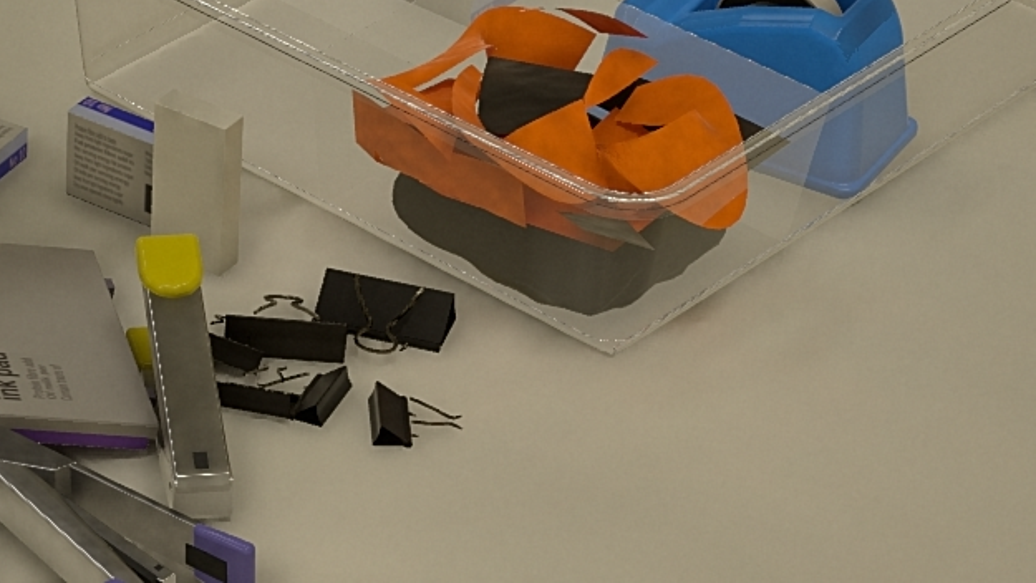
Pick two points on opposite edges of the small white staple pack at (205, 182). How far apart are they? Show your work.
Real size ≈ 2.8 cm
Edge pixels: (152, 181), (240, 184)
Size in pixels = √((240 - 152)² + (184 - 181)²) = 88 px
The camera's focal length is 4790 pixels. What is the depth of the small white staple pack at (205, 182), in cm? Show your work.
Distance = focal length × real size / size in pixels = 4790 × 2.8 / 88 = 152.4 cm
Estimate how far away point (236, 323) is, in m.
1.421
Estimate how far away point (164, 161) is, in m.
1.454
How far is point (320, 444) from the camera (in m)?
1.386
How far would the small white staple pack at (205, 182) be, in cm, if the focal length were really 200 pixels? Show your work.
Distance = focal length × real size / size in pixels = 200 × 2.8 / 88 = 6.4 cm
